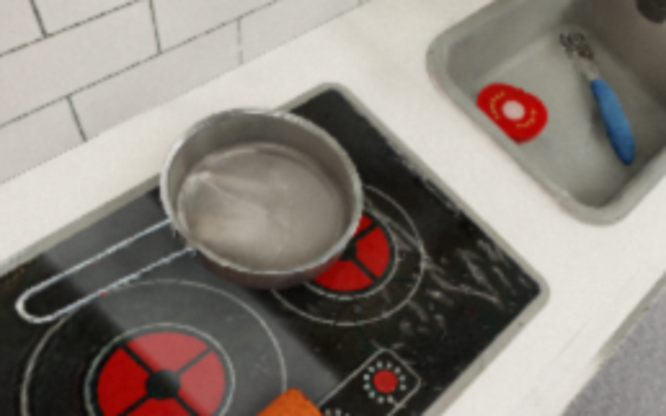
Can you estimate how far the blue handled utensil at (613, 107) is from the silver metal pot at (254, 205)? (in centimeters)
33.0
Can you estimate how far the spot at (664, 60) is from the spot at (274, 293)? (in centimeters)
41.3
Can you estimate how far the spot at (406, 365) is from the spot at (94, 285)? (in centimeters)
15.4
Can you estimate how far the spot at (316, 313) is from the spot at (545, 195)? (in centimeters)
17.5
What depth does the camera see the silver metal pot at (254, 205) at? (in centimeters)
38.0
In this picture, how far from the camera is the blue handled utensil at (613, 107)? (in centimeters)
53.1
